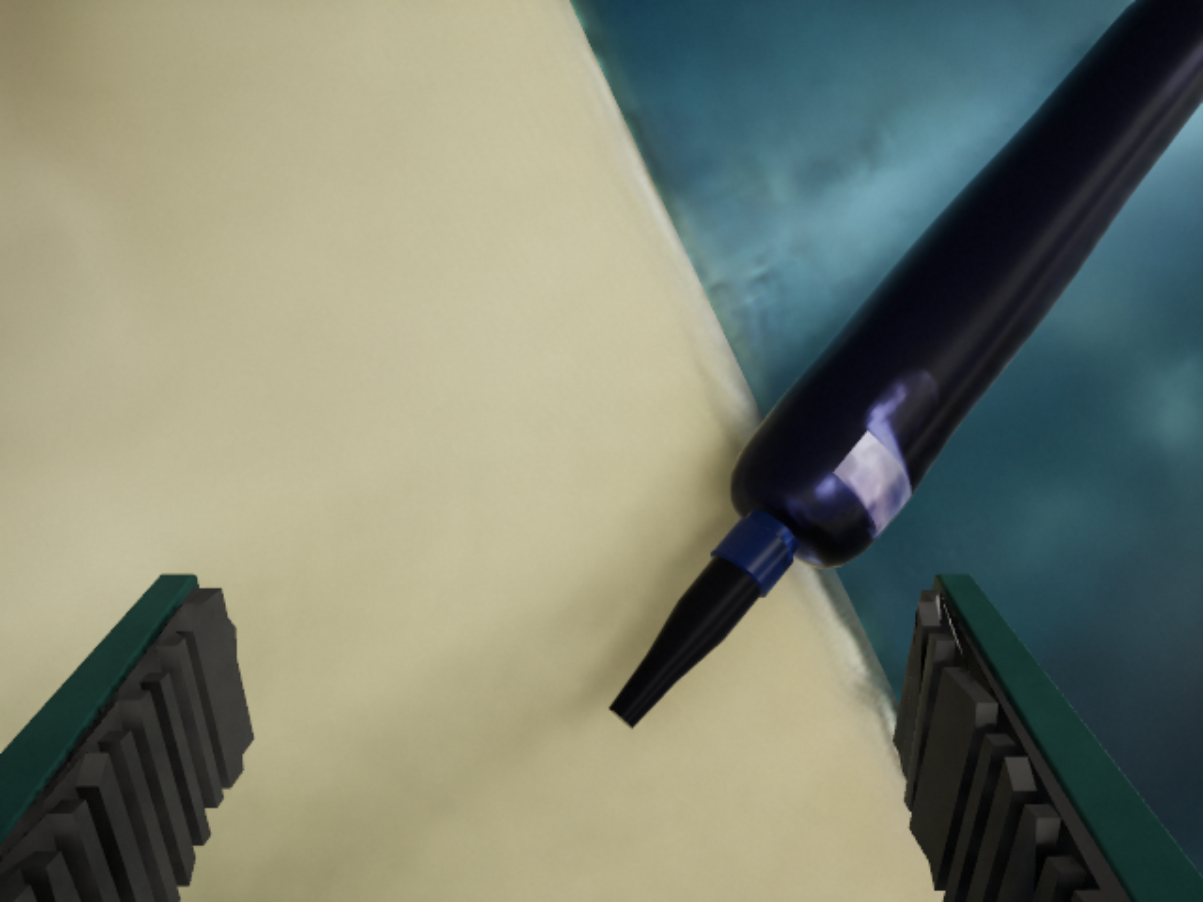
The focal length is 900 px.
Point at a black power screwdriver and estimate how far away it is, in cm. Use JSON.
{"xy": [882, 389], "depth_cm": 20.3}
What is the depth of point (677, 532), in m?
0.22
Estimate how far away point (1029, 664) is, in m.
0.09
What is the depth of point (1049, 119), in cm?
23.8
